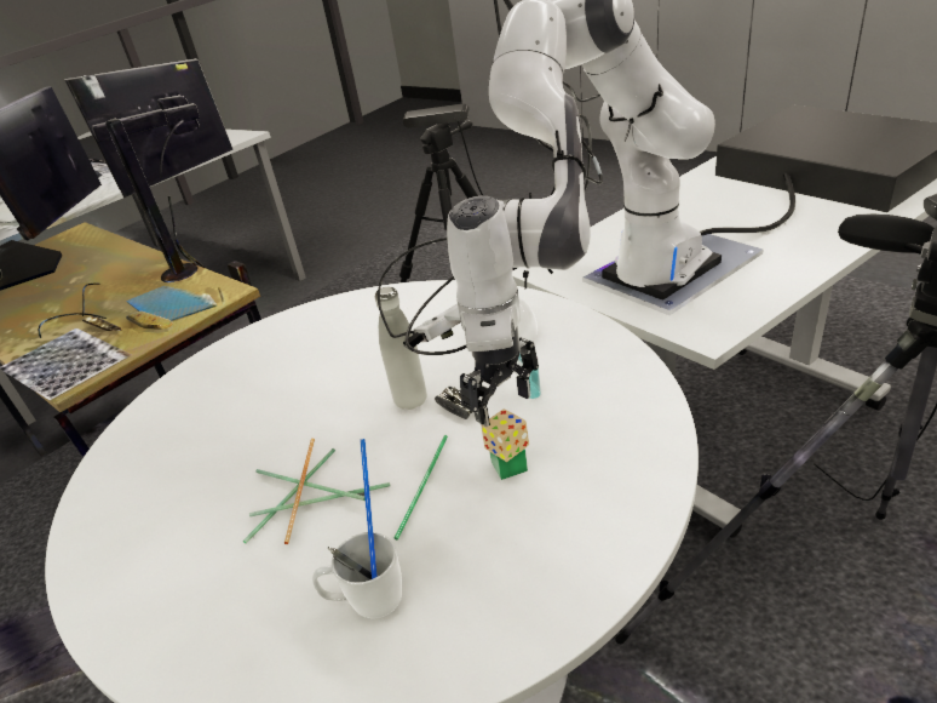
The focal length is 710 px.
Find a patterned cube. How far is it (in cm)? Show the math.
Location: (511, 427)
Opposite edges: (485, 449), (525, 419)
Span in pixels = sqrt((525 - 485)**2 + (449 - 419)**2) = 50 px
Physical span ~ 8.7 cm
Depth = focal length * physical span / span in pixels = 710 * 8.7 / 50 = 123.5 cm
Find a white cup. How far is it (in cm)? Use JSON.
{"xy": [367, 594], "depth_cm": 97.2}
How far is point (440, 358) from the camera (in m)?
1.522
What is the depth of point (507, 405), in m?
1.357
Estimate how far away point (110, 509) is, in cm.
132.0
